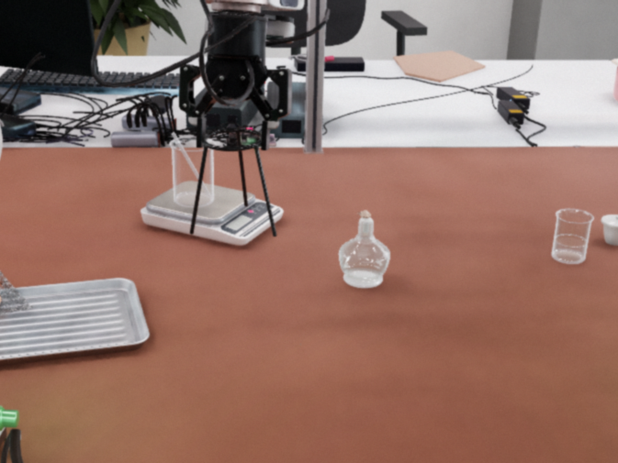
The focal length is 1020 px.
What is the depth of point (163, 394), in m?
1.22
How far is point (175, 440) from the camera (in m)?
1.14
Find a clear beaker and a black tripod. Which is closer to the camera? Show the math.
Clear beaker: pixel (567, 251), depth: about 157.8 cm
Black tripod: pixel (259, 134), depth: about 134.1 cm
Comparison: 134.1 < 157.8
Closer: black tripod
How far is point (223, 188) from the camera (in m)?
1.73
